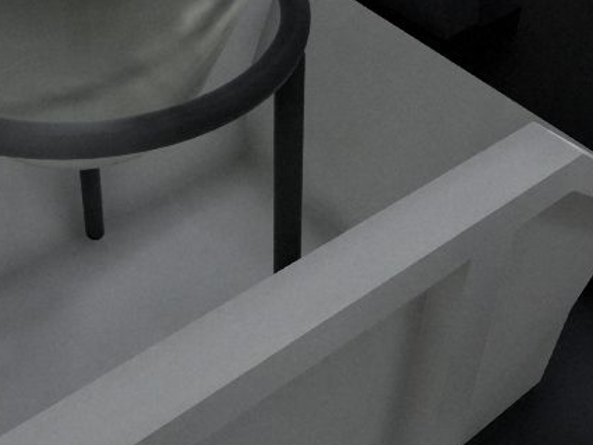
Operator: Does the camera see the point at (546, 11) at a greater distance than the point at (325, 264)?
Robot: Yes
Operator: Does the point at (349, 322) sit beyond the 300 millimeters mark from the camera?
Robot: No
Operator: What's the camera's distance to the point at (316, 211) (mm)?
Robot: About 323 millimeters
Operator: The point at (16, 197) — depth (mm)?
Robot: About 287 millimeters
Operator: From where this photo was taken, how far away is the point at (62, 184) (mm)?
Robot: About 296 millimeters
